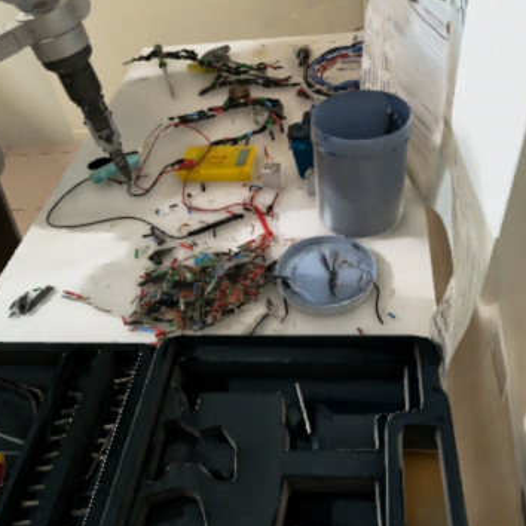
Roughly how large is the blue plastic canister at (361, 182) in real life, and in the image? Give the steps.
True span ≈ 20.6 cm
Endpoints: (361, 89), (361, 237)
Span in pixels = 237 - 89 = 148 px
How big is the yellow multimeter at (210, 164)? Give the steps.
True span ≈ 13.7 cm
Endpoints: (174, 164), (255, 164)
Span in pixels = 255 - 174 = 81 px
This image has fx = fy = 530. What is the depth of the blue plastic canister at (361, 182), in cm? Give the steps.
Distance from the camera = focal length × true span / span in pixels = 530 × 20.6 / 148 = 73.8 cm
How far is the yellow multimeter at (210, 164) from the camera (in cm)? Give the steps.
Distance from the camera = focal length × true span / span in pixels = 530 × 13.7 / 81 = 89.6 cm
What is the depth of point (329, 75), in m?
1.13
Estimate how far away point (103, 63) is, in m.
2.47
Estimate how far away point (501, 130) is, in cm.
35.3
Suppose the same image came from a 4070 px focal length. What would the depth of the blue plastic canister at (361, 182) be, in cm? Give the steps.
Distance from the camera = focal length × true span / span in pixels = 4070 × 20.6 / 148 = 566.5 cm
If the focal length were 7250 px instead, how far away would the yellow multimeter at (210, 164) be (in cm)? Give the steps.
Distance from the camera = focal length × true span / span in pixels = 7250 × 13.7 / 81 = 1226.2 cm
